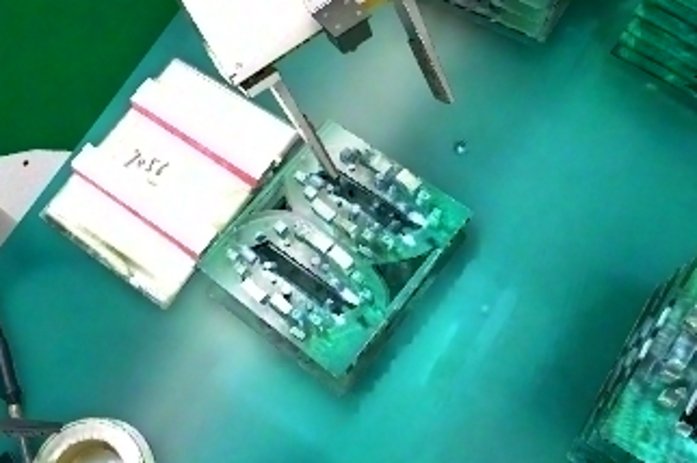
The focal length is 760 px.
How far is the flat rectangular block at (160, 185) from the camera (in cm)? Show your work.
Physical size ≈ 21.0 cm
Endpoints: (102, 263), (233, 88)
Size in the image = √((233 - 102)² + (263 - 88)²) = 219 px
Depth = focal length · physical size / size in the image = 760 · 21.0 / 219 = 72.9 cm
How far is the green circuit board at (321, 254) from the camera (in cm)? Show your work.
Physical size ≈ 17.1 cm
Endpoints: (267, 322), (395, 162)
Size in the image = √((395 - 267)² + (322 - 162)²) = 205 px
Depth = focal length · physical size / size in the image = 760 · 17.1 / 205 = 63.4 cm
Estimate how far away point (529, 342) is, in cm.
61.9
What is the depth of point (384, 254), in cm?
62.2
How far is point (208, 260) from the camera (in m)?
0.644
